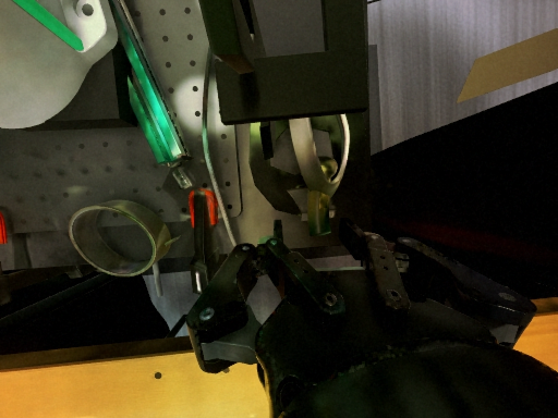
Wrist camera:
please estimate depth for the surface at (7, 247) 207 mm
Need to know the nearer one: the surface at (9, 193) or the surface at (455, 302). the surface at (455, 302)
If I drew a straight line from the surface at (343, 54) to the surface at (85, 159), how long would it be? 264 mm
What's the distance to the surface at (146, 272) from the camera position? 1076 mm
Tell me if the surface at (343, 54) is beyond 100 mm from the camera. Reply YES or NO. NO
Straight-line distance, the surface at (9, 193) to the surface at (455, 302)? 394 mm
Give me the depth of the surface at (198, 307). 71 mm
